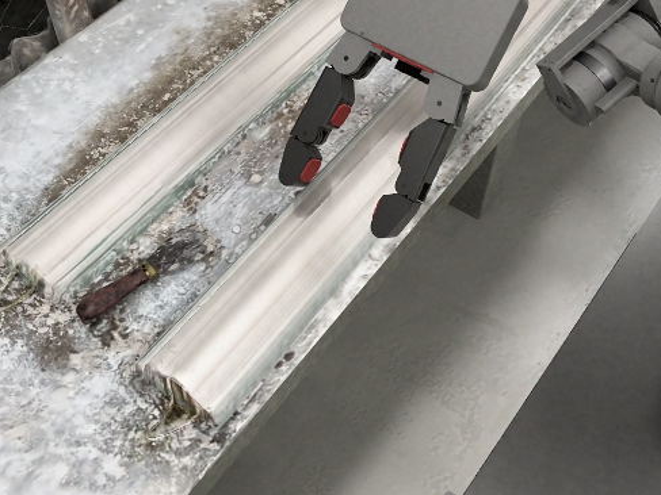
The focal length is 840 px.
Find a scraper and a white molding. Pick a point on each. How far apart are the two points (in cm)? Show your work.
Scraper: pixel (165, 254), depth ≈ 105.6 cm
White molding: pixel (191, 349), depth ≈ 95.3 cm
Offset in the image plane ≈ 11.9 cm
Depth offset = 105.6 - 95.3 = 10.3 cm
Total distance = sqrt(offset in the image plane^2 + depth offset^2) = sqrt(11.9^2 + 10.3^2) = 15.7 cm
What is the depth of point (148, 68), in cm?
127.7
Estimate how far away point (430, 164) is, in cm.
90.3
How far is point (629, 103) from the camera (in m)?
2.450
